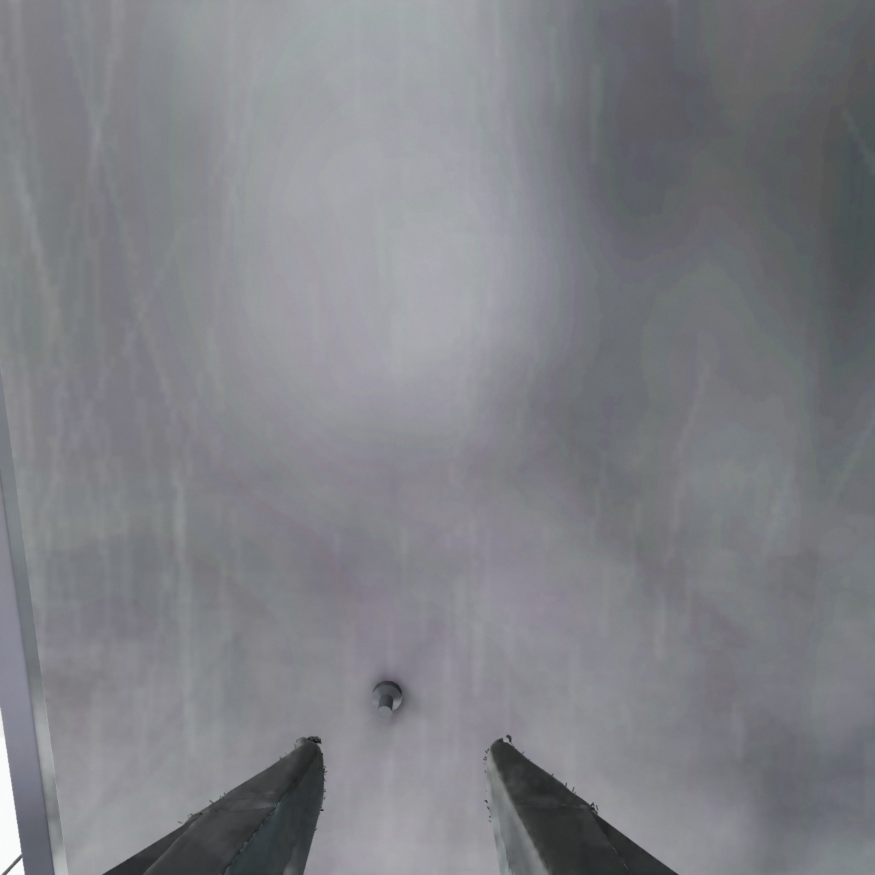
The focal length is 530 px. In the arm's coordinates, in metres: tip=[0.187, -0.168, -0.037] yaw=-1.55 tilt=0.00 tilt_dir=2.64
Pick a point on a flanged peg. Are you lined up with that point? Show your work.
Flanged peg: at (383, 695)
Going straight down, the gripper lands at: (416, 640)
Gap right in the picture ~ -0.008 m
Gap up in the picture ~ -0.014 m
Picture right, in the arm's axes = (cos(yaw), sin(yaw)) = (cos(-1.55), sin(-1.55)) = (0.021, -1.000)
Picture up, in the arm's axes = (-sin(yaw), cos(yaw)) = (1.000, 0.021)
Move = gap right * picture right + gap up * picture up = -0.008 * (0.021, -1.000) + (-0.014) * (1.000, 0.021) = (-0.014, 0.008) m
Goal = tip + move = (0.187, -0.168) + (-0.014, 0.008) = (0.173, -0.160) m
Distance to move = sqrt((-0.014)**2 + 0.008**2) = 0.016 m
Lined up (within 0.02 m)? 0.016 < 0.02, so yes
